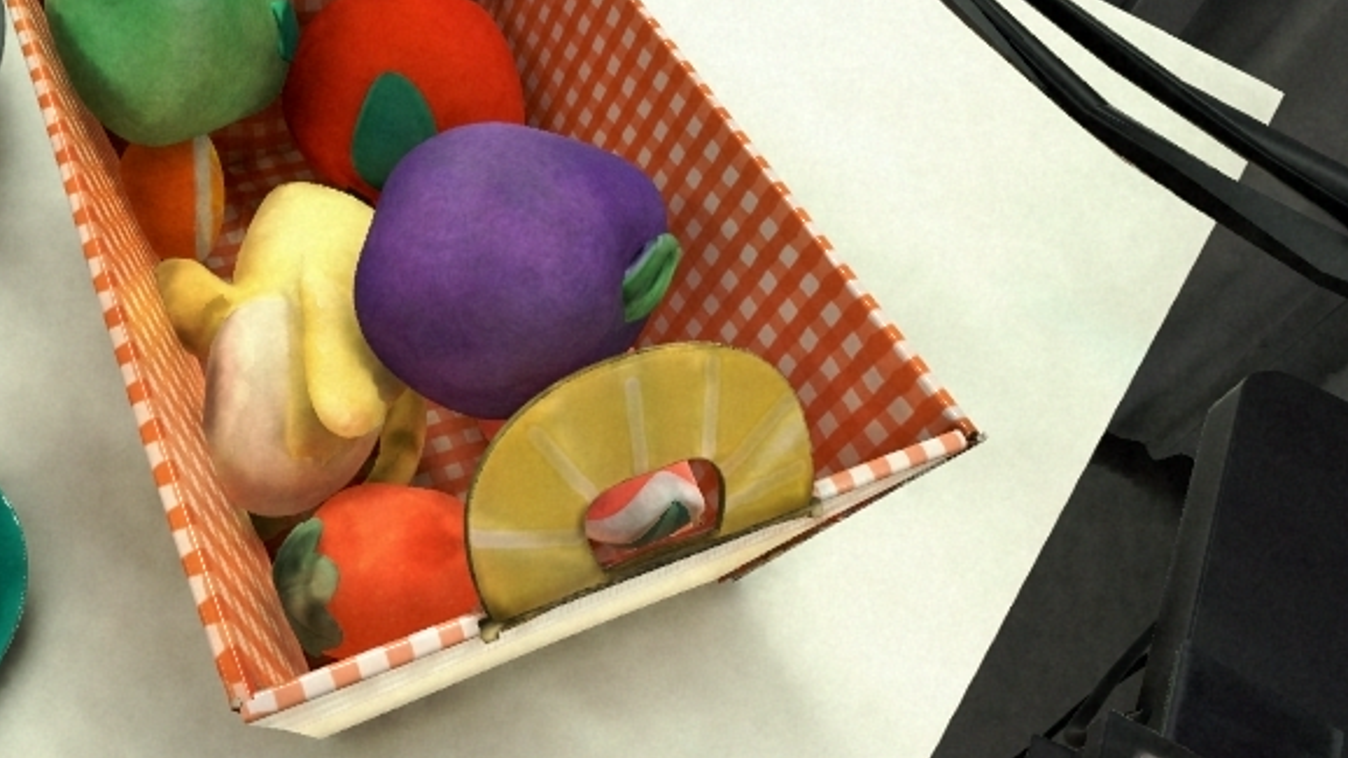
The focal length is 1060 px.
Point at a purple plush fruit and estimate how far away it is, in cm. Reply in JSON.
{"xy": [511, 276], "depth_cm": 23.3}
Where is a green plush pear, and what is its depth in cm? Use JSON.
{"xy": [213, 38], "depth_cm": 29.4}
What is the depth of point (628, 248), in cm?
25.3
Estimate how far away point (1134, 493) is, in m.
1.364
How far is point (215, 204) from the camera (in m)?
0.336
